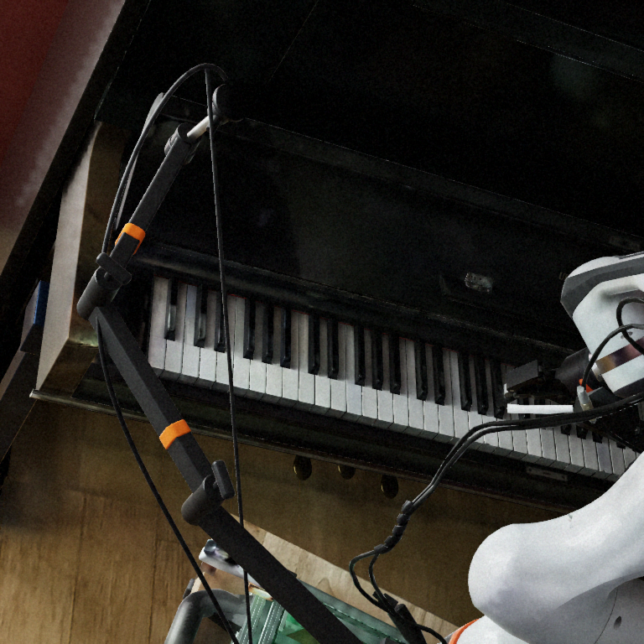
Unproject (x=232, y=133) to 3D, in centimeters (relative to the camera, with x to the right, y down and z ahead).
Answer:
(-11.3, -23.9, 182.6)

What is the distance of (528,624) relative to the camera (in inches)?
55.66

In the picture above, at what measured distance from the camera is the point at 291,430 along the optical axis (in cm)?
194.4

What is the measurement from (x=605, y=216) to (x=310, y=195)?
0.451m

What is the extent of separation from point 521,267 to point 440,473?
70.7 cm

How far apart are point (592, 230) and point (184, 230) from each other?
0.569m

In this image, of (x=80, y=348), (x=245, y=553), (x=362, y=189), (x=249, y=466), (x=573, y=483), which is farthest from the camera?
(x=249, y=466)

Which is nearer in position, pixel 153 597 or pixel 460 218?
pixel 460 218

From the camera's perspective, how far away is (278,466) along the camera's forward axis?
2.767m

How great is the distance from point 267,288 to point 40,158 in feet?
1.327

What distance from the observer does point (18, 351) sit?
2087 mm

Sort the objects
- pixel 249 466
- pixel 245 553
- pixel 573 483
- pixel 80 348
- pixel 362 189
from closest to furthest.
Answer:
1. pixel 245 553
2. pixel 80 348
3. pixel 362 189
4. pixel 573 483
5. pixel 249 466

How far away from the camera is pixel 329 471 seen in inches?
110.63

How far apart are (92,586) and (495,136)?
109.8cm

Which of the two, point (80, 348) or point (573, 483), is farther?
point (573, 483)

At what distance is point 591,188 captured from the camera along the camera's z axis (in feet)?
6.643

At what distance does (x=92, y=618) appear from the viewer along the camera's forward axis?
2.459 metres

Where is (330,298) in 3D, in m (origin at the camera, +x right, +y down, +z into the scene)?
(0.012, -0.032, 1.997)

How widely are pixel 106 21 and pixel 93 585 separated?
42.48 inches

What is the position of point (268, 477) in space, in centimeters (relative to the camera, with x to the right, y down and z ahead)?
(-10.2, 29.7, 274.5)

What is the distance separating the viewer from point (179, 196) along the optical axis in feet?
6.148

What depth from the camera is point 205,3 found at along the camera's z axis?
1.716 metres

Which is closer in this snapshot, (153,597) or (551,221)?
(551,221)
